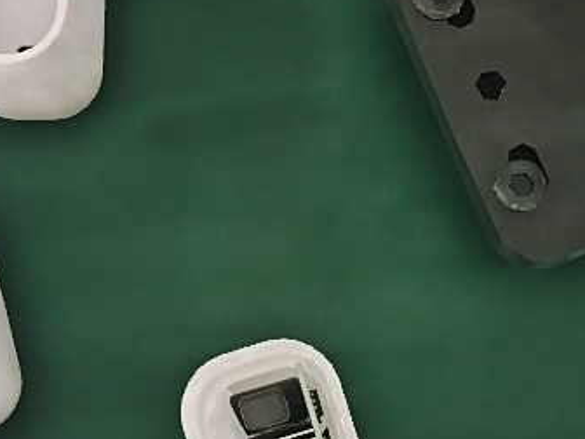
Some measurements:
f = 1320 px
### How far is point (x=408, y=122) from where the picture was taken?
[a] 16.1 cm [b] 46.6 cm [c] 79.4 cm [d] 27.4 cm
d

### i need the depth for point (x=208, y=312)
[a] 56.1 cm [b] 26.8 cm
b

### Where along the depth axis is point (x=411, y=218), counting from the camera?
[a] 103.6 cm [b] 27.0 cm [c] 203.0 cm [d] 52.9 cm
b

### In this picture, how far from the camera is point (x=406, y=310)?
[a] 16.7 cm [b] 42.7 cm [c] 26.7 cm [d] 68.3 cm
c

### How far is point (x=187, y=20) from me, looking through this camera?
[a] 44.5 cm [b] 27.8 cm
b

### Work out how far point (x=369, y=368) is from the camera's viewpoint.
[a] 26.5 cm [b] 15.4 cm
a

